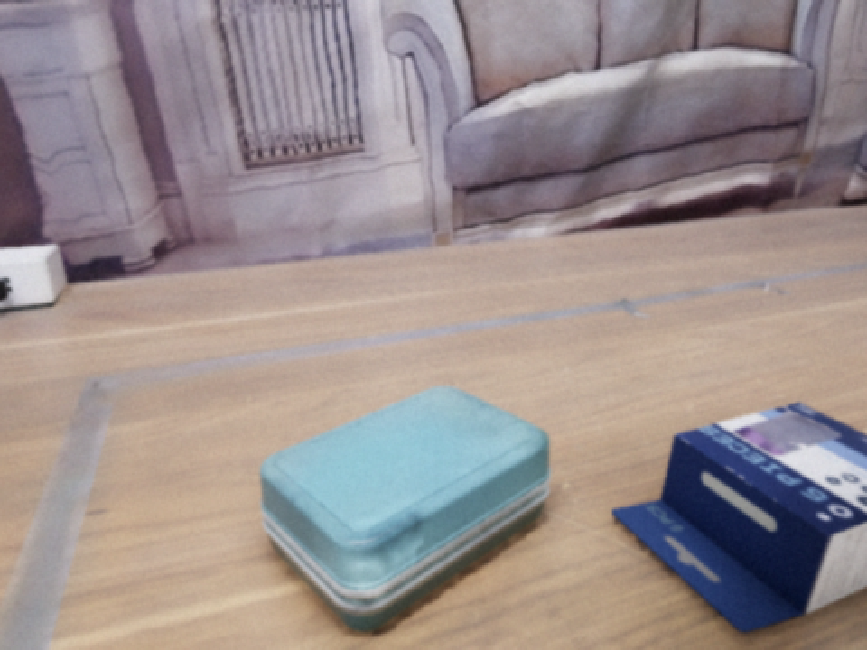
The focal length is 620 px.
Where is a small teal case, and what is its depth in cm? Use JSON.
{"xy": [454, 472], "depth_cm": 25.9}
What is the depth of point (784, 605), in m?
0.245
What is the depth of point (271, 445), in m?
0.365
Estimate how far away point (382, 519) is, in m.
0.232
